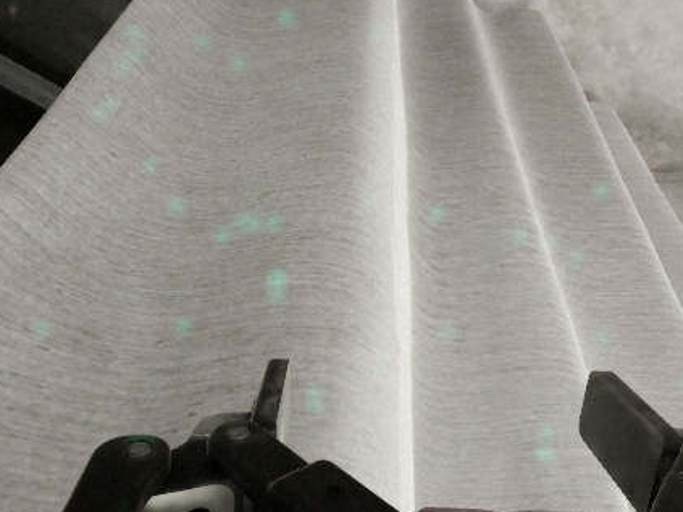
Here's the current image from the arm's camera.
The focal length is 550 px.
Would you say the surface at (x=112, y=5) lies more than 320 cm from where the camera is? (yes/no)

No

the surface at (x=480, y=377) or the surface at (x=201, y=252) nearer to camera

The surface at (x=201, y=252)

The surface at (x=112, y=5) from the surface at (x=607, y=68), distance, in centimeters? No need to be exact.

129 cm

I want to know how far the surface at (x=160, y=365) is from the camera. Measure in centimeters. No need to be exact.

29 cm

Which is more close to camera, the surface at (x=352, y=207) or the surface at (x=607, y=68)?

The surface at (x=352, y=207)

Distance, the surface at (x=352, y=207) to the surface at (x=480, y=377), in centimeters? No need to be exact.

23 cm

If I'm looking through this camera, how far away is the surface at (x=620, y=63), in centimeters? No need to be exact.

145 cm

